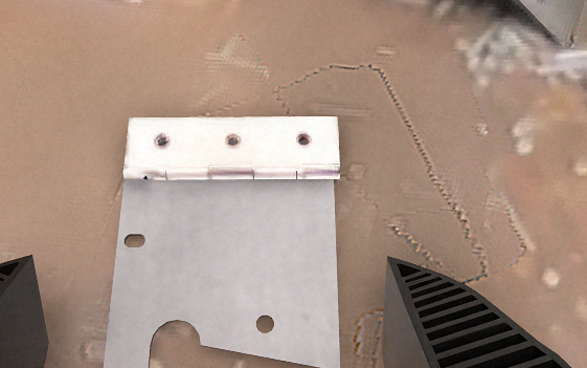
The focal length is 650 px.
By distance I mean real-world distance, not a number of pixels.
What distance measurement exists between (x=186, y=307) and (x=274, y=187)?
3.9cm

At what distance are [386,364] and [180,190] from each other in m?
0.071

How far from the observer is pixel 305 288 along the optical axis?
164 millimetres

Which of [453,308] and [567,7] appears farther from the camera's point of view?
[567,7]

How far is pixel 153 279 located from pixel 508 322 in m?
0.088

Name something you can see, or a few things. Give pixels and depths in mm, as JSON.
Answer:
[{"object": "grey metal plate", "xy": [224, 288], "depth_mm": 164}, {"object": "white hinge", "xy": [195, 147], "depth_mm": 176}]

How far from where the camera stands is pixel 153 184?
0.176 metres

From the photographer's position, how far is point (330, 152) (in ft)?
0.575

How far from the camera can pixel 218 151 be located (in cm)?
17.5

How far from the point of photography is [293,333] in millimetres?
160

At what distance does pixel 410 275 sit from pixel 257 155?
0.060 meters

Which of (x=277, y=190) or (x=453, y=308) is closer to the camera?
(x=453, y=308)

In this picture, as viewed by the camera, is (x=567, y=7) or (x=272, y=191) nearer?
(x=272, y=191)

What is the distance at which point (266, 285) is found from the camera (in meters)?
0.164

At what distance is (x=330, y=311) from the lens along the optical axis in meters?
0.162

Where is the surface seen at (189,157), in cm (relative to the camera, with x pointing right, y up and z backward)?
(-2.8, 0.7, -17.4)

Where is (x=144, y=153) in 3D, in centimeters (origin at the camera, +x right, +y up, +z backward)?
(-4.0, 0.8, -17.5)

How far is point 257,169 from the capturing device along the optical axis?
17.3 centimetres
